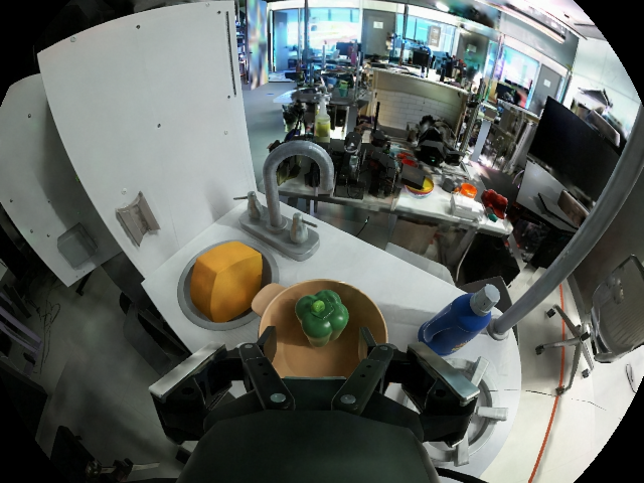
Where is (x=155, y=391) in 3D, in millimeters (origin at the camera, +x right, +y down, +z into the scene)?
(-67, 61, 67)

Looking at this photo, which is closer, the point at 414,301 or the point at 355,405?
the point at 355,405

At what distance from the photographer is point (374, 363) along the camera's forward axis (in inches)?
3.99

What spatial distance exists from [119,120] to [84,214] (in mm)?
358

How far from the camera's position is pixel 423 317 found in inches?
11.71

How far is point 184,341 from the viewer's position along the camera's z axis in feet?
0.87

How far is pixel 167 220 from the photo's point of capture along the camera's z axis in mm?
334

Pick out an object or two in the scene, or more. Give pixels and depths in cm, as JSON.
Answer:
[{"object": "play kitchen", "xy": [154, 184], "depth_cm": 28.8}, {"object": "tap knob", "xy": [300, 235], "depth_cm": 35.4}, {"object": "green pepper", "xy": [327, 309], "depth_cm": 21.0}, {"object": "large orange block", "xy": [225, 270], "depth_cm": 29.4}, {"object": "blue bottle", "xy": [440, 335], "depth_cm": 22.5}, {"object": "spray bottle", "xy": [323, 120], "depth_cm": 118.7}]

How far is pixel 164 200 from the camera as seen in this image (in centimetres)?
31.5

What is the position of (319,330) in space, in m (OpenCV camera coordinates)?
(-0.002, 0.077, 0.198)

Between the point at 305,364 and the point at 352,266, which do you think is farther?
the point at 352,266

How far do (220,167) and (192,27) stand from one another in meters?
0.24

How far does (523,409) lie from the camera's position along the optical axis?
78.2 centimetres

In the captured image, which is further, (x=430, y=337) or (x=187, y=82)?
(x=187, y=82)

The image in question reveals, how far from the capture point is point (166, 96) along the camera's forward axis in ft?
0.78

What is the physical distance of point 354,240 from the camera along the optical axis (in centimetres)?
39.5

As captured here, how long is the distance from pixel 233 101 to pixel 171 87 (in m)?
0.12

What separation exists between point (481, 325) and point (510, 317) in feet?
0.36
